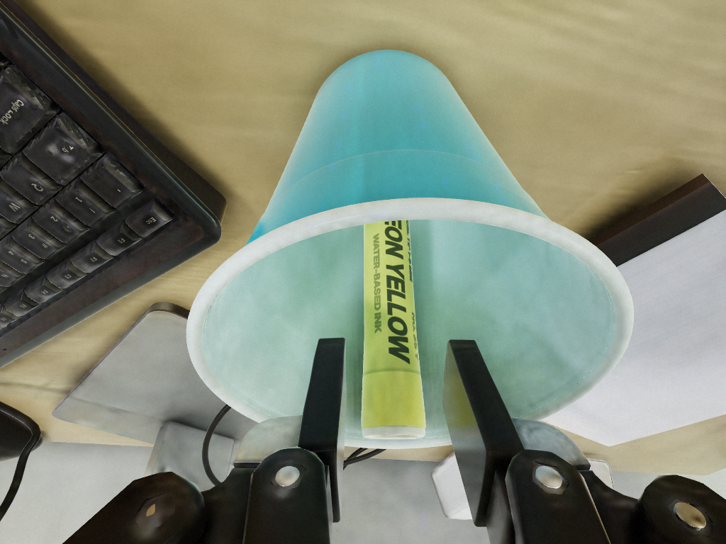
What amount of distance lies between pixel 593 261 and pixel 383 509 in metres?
0.535

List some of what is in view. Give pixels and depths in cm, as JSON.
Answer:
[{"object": "highlighter", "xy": [386, 386], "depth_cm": 11.5}, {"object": "black cable", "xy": [206, 445], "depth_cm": 30.2}]

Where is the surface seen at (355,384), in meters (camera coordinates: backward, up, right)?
(-0.134, -0.038, -0.002)

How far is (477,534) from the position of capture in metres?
0.505

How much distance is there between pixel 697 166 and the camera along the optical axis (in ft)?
0.619

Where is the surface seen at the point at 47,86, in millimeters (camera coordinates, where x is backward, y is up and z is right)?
(-141, 66, -111)

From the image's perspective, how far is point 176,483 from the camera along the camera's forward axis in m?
0.062

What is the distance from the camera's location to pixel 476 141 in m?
0.099

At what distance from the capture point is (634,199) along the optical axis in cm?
20.2

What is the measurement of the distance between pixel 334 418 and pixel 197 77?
5.73 inches

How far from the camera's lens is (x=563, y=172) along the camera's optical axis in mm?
191

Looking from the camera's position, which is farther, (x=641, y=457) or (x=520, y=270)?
(x=641, y=457)

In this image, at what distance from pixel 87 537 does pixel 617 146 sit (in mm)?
219

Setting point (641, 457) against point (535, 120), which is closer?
point (535, 120)

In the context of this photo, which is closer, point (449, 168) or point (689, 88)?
point (449, 168)

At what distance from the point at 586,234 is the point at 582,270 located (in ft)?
0.516

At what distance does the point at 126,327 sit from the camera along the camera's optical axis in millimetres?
281

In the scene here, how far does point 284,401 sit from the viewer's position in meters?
0.119
